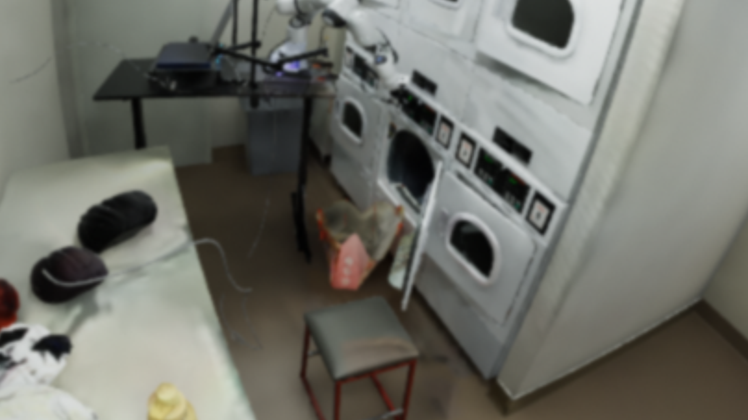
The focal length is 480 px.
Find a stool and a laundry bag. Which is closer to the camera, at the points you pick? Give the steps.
Stool: at (382, 341), depth ≈ 176.1 cm
Laundry bag: at (345, 272), depth ≈ 269.2 cm
Compare the depths: 176.1 < 269.2
Answer: stool
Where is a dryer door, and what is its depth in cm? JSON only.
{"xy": [476, 250], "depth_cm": 209.6}
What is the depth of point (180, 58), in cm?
207.2
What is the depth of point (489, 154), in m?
1.966
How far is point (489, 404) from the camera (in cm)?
219.7
